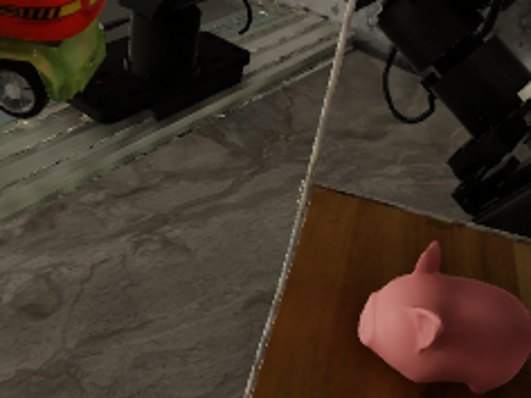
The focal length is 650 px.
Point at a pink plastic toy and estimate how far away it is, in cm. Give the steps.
Pixel: (435, 342)
Opposite edges: (414, 382), (483, 281)
Apparent size = sqrt((483 - 414)^2 + (382 - 281)^2) = 122 px
Physical size: about 3.5 cm
Depth = focal length * physical size / apparent size = 650 * 3.5 / 122 = 18.6 cm
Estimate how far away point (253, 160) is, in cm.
55.3
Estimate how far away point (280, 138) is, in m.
0.589
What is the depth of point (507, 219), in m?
0.391
